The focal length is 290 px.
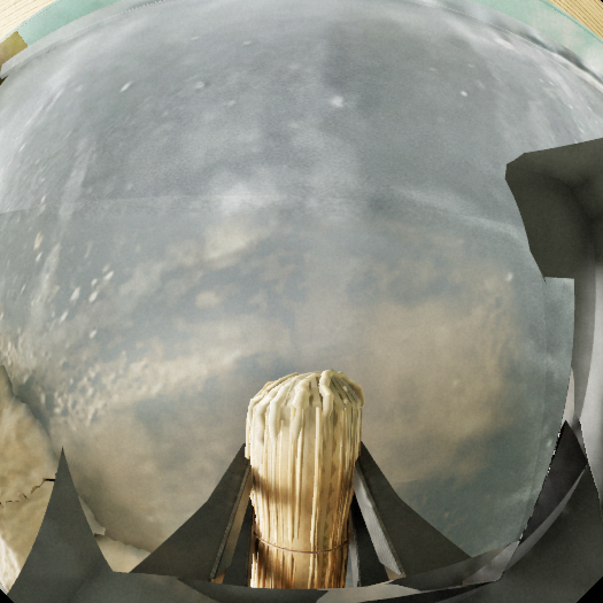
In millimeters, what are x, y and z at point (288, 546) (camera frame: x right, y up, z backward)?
(-4, -80, -71)

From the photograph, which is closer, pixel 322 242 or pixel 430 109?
pixel 322 242

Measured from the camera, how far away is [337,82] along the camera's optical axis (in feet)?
0.551

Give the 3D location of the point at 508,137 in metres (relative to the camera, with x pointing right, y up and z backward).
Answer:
(0.166, 0.128, -0.162)

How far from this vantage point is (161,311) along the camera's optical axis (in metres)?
0.138

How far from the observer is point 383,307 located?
13.7 cm

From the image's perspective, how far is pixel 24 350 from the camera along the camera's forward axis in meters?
0.130

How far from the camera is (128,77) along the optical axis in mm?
176

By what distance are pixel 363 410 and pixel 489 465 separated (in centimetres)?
8.7

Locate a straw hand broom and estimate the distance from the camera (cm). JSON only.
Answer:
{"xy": [293, 426], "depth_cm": 7.5}

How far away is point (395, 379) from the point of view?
5.13 inches

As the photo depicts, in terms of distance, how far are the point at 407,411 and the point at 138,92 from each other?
0.298 metres

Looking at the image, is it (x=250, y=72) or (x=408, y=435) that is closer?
(x=408, y=435)

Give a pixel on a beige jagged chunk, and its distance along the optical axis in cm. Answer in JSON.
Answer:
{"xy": [24, 465], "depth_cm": 10.2}

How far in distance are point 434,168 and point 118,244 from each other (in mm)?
198

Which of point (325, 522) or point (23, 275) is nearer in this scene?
point (325, 522)

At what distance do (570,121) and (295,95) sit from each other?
0.978 feet

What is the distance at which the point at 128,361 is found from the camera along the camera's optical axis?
0.436 ft

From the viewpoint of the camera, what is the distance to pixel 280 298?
5.45 inches
